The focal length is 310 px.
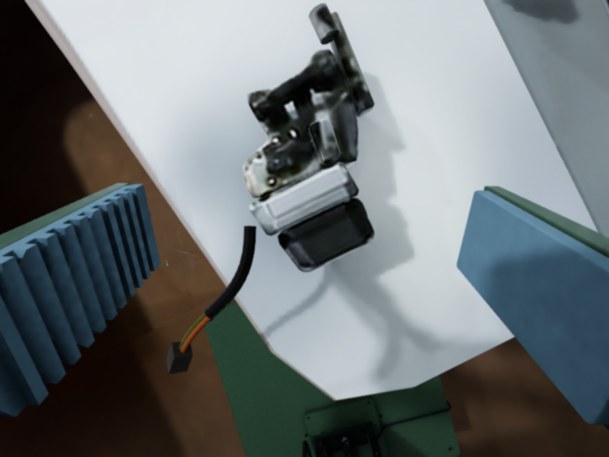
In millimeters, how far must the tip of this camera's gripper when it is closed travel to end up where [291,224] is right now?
42

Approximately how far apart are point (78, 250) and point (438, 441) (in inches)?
36.91

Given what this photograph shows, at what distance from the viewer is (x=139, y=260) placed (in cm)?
7.9

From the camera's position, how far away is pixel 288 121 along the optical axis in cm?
13.8

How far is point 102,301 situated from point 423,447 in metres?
0.92

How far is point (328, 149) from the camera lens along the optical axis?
0.416ft

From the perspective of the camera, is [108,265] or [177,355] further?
[177,355]

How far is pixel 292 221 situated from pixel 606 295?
0.09 m

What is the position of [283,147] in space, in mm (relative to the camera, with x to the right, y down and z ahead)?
(-9, -37, 137)

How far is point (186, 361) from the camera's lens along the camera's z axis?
144mm

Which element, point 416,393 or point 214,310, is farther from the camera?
point 416,393

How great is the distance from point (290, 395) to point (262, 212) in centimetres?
74.7

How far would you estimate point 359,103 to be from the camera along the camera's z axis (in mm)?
138

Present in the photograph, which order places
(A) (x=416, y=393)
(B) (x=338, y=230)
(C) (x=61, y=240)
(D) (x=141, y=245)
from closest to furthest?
(C) (x=61, y=240), (D) (x=141, y=245), (B) (x=338, y=230), (A) (x=416, y=393)

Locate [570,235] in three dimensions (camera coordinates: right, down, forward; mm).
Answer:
(46, 1, 53)

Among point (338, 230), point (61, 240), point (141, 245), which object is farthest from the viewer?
point (338, 230)

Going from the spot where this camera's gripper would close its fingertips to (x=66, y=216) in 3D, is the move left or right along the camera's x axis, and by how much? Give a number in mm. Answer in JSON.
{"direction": "left", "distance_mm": 46}

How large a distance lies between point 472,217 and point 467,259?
0.037 ft

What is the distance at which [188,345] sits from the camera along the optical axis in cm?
14.7

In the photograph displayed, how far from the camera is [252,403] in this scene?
749 millimetres

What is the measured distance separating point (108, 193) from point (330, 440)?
800 millimetres

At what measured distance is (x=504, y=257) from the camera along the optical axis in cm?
6.6

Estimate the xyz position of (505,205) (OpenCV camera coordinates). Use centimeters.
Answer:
(4.4, -0.5, 6.7)

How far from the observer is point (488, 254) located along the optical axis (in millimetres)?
71

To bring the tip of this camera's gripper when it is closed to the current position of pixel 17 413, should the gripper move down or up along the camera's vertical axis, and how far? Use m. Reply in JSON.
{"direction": "down", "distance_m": 0.029}

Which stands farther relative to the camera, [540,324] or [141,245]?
[141,245]

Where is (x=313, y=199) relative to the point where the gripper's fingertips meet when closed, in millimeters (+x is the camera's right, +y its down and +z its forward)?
(3, -12, 40)
